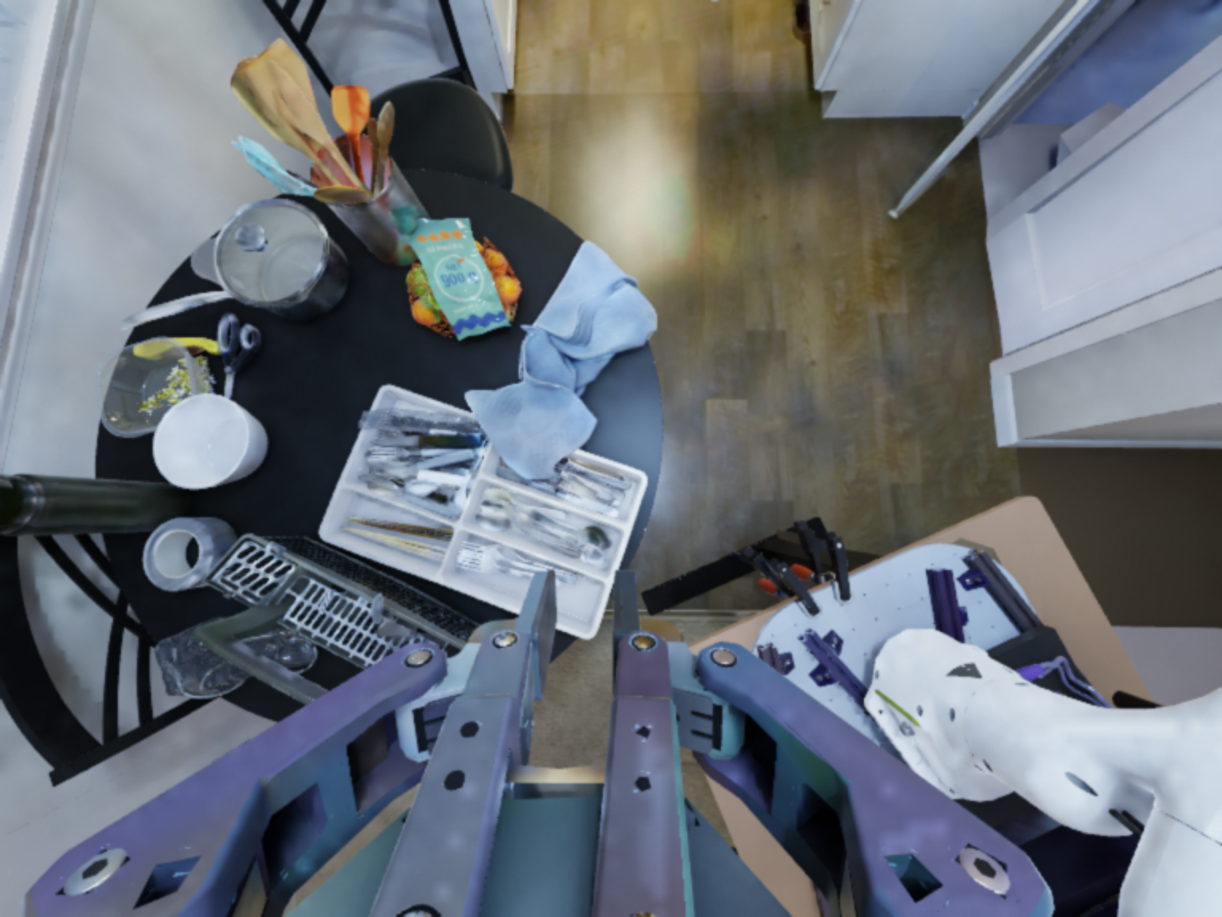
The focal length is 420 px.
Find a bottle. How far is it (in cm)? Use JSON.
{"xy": [159, 505], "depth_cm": 71.0}
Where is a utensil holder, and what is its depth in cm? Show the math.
Pixel: (384, 195)
Edge pixels: (304, 195), (369, 102)
Span in pixels = √((369 − 304)² + (195 − 102)²) = 113 px
Real span ≈ 17.5 cm
Depth = focal length × real span / span in pixels = 420 × 17.5 / 113 = 65.0 cm
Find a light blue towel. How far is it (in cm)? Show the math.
Pixel: (576, 349)
Edge pixels: (498, 453), (634, 279)
Span in pixels = √((634 − 498)² + (453 − 279)²) = 221 px
Real span ≈ 41.6 cm
Depth = focal length × real span / span in pixels = 420 × 41.6 / 221 = 79.1 cm
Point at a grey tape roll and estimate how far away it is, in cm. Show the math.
Pixel: (179, 530)
Edge pixels: (190, 517), (190, 588)
Span in pixels = 588 − 517 = 71 px
Real span ≈ 11.8 cm
Depth = focal length × real span / span in pixels = 420 × 11.8 / 71 = 69.8 cm
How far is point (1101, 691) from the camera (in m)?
0.65
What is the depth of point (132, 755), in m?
0.90
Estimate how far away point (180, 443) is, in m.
0.73
